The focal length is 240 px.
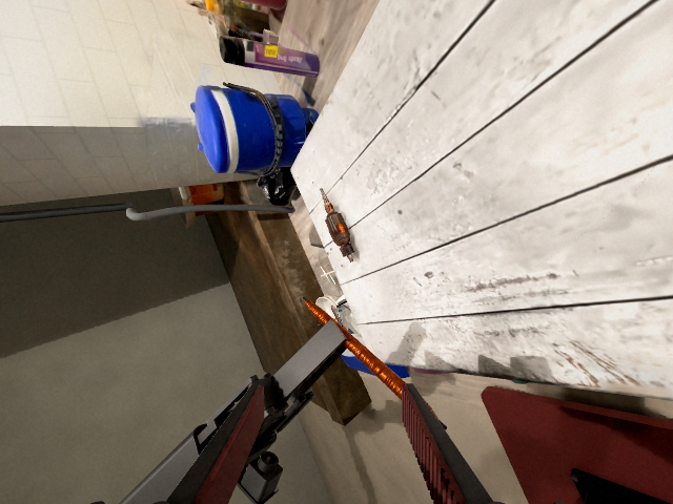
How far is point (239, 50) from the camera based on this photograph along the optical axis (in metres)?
0.646

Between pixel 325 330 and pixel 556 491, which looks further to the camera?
pixel 556 491

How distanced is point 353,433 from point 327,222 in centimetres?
155.3

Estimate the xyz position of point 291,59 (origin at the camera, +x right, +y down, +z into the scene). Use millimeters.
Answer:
(-136, -586, 730)

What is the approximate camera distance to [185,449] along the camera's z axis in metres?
0.194

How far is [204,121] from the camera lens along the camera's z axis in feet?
2.179

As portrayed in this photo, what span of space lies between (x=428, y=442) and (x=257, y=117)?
80.6 cm

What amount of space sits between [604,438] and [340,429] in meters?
1.555

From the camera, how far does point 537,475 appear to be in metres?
0.559

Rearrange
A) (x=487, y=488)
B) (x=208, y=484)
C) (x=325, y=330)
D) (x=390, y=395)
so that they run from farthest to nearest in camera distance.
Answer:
1. (x=390, y=395)
2. (x=487, y=488)
3. (x=325, y=330)
4. (x=208, y=484)

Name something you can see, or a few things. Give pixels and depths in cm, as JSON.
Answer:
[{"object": "brown motor rotor", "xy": [341, 239], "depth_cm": 43.0}, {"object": "large blue water cooler", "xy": [244, 134], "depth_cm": 69.2}, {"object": "purple spray can", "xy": [305, 65], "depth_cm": 76.0}]

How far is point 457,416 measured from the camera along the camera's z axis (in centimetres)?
75.7

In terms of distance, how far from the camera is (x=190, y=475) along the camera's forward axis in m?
0.089

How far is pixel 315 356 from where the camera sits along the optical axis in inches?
8.30

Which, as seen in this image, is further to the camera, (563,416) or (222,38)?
(222,38)

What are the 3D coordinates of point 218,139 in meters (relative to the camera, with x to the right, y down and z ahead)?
(-0.324, -0.310, 0.659)

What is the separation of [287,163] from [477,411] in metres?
0.982

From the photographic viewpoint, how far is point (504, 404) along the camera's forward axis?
1.889ft
